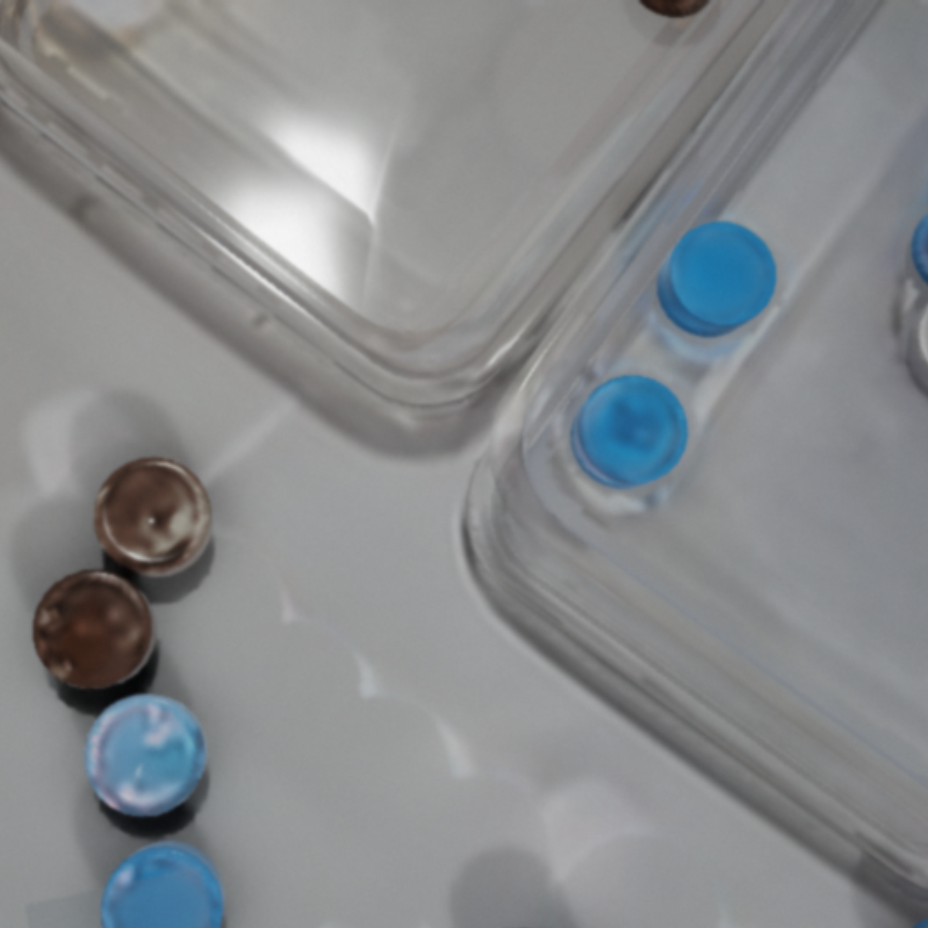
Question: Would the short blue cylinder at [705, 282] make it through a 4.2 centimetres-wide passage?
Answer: Yes

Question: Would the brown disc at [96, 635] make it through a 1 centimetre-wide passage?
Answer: No

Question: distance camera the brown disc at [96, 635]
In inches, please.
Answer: Somewhere near 8.5 inches.

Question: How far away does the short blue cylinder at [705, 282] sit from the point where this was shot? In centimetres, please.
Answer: The short blue cylinder at [705, 282] sits about 22.8 centimetres away.

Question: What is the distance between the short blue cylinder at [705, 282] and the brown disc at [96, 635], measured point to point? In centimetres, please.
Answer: Somewhere around 12.0 centimetres.

